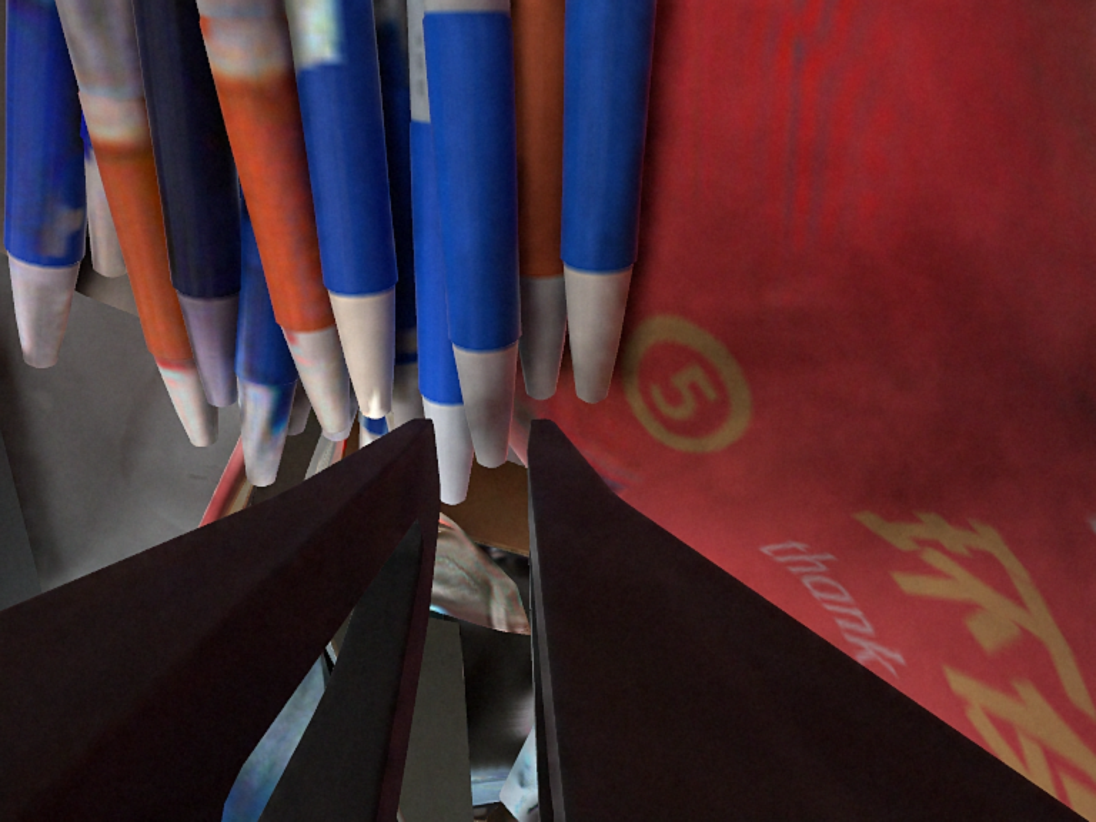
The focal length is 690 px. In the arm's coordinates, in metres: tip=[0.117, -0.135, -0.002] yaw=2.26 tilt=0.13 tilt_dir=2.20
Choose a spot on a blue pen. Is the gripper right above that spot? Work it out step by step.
Blue pen: pixel (461, 69)
Spot straight below the gripper: (482, 437)
Offset right in the picture ≈ 0.000 m
Offset up in the picture ≈ 0.049 m
Picture right, in the arm's axes = (cos(yaw), sin(yaw)) = (cos(2.26), sin(2.26)) = (-0.636, 0.772)
Picture up, in the arm's axes = (-sin(yaw), cos(yaw)) = (-0.772, -0.636)
Move = offset right × picture right + offset up × picture up = 0.000 × (-0.636, 0.772) + 0.049 × (-0.772, -0.636) = (-0.038, -0.031) m
Goal = tip + move = (0.117, -0.135) + (-0.038, -0.031) = (0.079, -0.166) m
Length of the move = √((-0.038)² + (-0.031)²) = 0.049 m
Lined up (within 0.02 m)? 0.049 ≥ 0.02, so no
